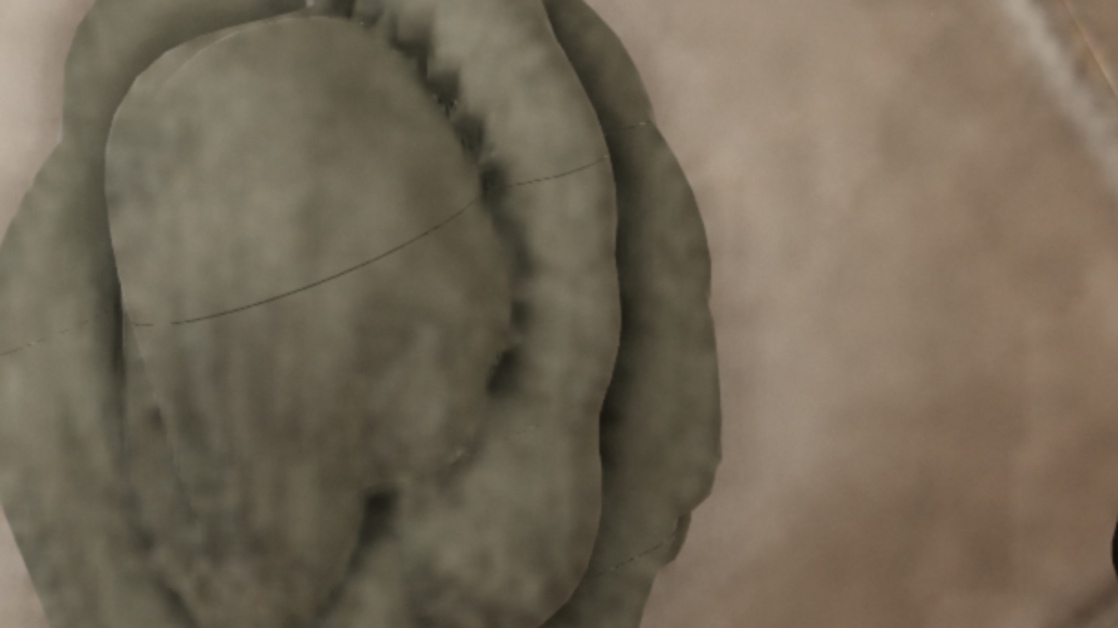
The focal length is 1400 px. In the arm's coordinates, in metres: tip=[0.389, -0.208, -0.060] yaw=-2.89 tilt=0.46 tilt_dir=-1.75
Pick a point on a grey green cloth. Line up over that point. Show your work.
Grey green cloth: at (270, 248)
Going straight down, the gripper lands at: (436, 443)
Gap right in the image ≈ -0.015 m
Gap up in the image ≈ 0.021 m
Image right, in the arm's axes = (cos(yaw), sin(yaw)) = (cos(-2.89), sin(-2.89)) = (-0.969, -0.249)
Image up, in the arm's axes = (-sin(yaw), cos(yaw)) = (0.249, -0.969)
Move = gap right * image right + gap up * image up = -0.015 * (-0.969, -0.249) + 0.021 * (0.249, -0.969) = (0.020, -0.017) m
Target = tip + move = (0.389, -0.208) + (0.020, -0.017) = (0.409, -0.225) m
Distance to move = sqrt(0.020^2 + (-0.017)^2) = 0.026 m
Lined up to begin with (within 0.02 m)? 0.026 >= 0.02, so no
